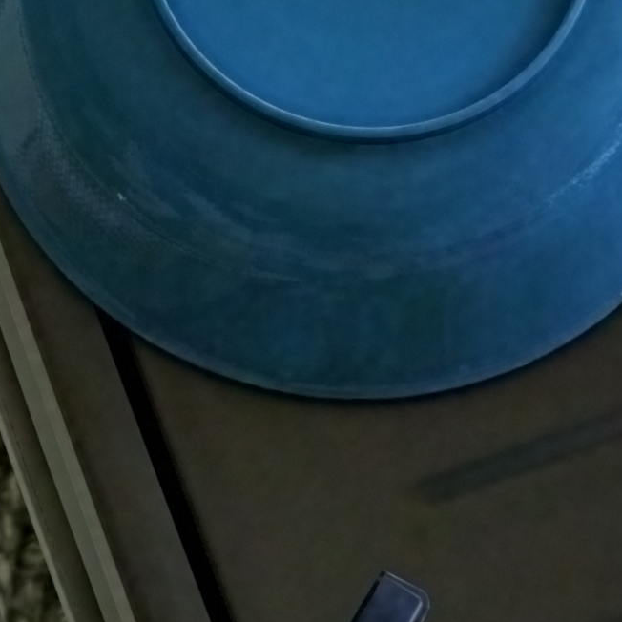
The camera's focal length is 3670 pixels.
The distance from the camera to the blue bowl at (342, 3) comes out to 51 cm.
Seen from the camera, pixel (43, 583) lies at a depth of 78 cm.
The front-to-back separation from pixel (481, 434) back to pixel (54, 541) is 16 cm.
